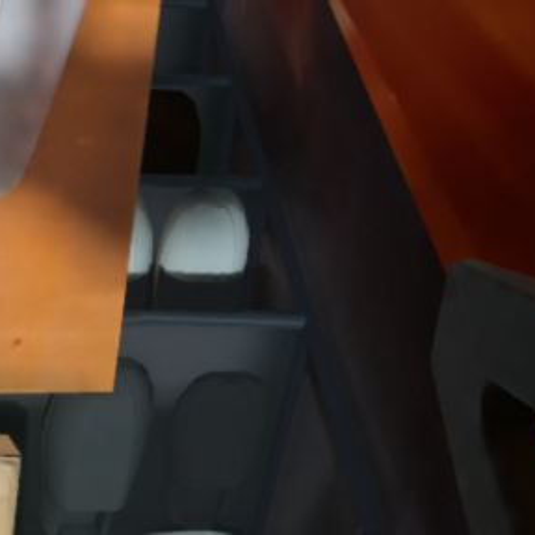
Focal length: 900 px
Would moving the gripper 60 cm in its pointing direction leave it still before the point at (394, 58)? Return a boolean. false
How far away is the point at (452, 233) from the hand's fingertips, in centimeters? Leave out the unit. 24.1
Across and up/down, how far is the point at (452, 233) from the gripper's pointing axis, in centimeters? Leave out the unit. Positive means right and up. (11.8, -9.5)
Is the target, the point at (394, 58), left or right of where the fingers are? right
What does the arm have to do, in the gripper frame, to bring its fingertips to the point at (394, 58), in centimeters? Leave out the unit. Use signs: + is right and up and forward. (11.7, -6.6, 28.4)
